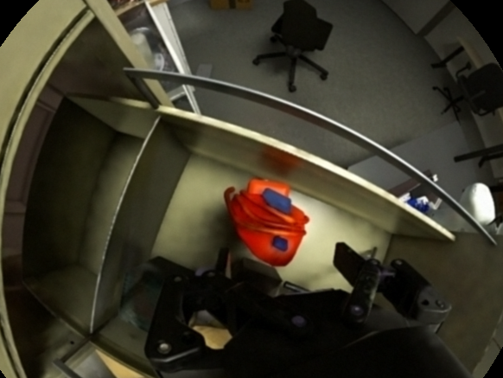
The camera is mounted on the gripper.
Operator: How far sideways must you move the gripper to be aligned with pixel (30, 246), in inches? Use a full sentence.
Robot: Taken left-right from the claw, pixel (30, 246) is located 15.6 inches left.
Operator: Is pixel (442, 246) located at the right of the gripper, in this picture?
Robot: Yes.
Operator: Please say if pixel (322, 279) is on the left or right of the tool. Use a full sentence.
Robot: The side of the gripper that pixel (322, 279) is on is the right.
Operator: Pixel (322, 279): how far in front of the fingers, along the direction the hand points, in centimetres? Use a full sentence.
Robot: Looking down the gripper's axis, the fingertips are behind pixel (322, 279) by 15.4 centimetres.
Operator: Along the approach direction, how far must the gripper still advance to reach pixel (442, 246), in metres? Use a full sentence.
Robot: Moving straight along its axis, the tool tip reaches the level of pixel (442, 246) after 0.030 metres.
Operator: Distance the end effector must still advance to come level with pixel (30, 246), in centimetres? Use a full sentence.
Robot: The gripper's remaining advance to be level with pixel (30, 246) is 3.0 centimetres.
